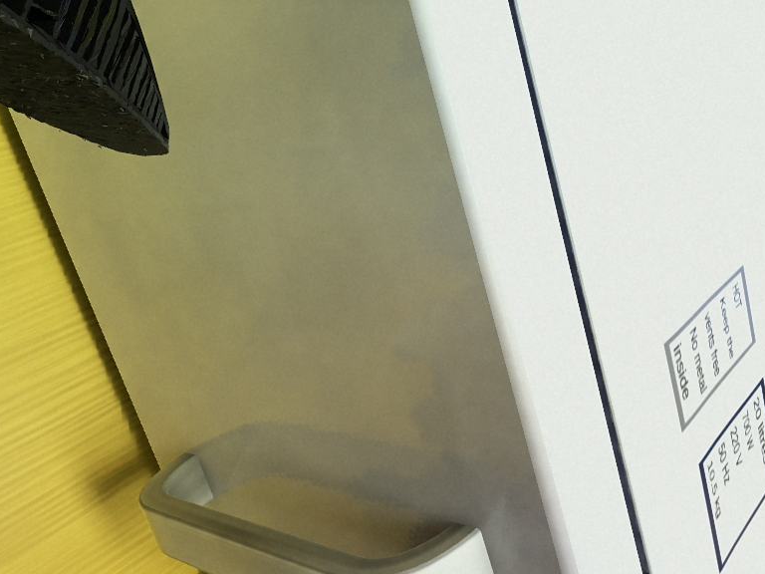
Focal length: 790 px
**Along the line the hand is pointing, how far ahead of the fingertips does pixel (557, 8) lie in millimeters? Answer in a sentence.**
Looking down the gripper's axis, the fingertips are behind pixel (557, 8) by 14 millimeters.

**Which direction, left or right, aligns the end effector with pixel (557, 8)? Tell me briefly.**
To grasp pixel (557, 8), the jaws have to slide right.

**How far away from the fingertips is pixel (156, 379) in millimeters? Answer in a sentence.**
Measured at the fingertips, my distance to pixel (156, 379) is 151 millimeters.

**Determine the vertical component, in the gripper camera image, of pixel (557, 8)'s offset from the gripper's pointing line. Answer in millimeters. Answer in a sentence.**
The TCP, moving up or down in the tool frame to center on pixel (557, 8), needs to go 92 millimeters up.

